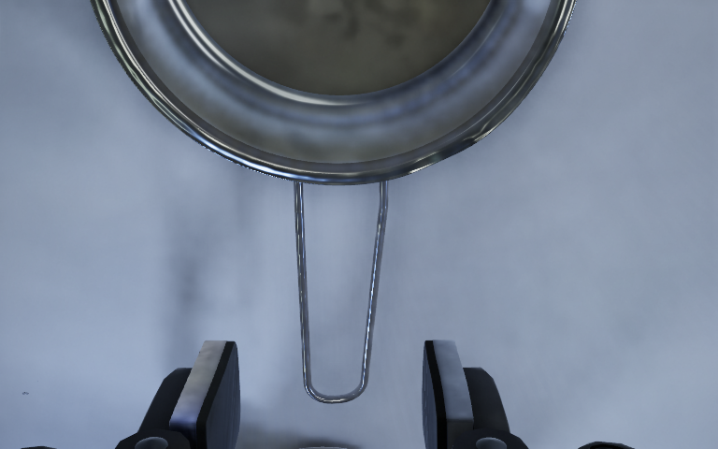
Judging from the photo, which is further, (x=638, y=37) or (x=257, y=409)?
(x=257, y=409)

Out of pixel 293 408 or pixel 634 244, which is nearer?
pixel 634 244

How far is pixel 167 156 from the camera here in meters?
0.22

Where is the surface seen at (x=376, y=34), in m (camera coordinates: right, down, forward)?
(0.004, -0.045, 0.198)

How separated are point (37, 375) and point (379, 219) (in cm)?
12.9

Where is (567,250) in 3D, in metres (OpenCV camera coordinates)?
(0.058, 0.007, 0.231)

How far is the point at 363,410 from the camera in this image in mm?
264

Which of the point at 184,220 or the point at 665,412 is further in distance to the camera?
the point at 665,412

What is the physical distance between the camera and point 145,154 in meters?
0.22

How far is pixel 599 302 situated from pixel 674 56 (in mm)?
74

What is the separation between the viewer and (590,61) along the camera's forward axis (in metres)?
0.20

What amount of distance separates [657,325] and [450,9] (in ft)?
0.38

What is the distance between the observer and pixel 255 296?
9.49 inches

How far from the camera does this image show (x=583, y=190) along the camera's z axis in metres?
0.22

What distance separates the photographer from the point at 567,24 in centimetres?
17.0

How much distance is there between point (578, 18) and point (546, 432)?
136mm

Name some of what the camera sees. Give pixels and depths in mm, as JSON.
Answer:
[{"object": "pan", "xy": [337, 61], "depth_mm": 202}]

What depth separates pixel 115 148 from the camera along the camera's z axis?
21.6cm
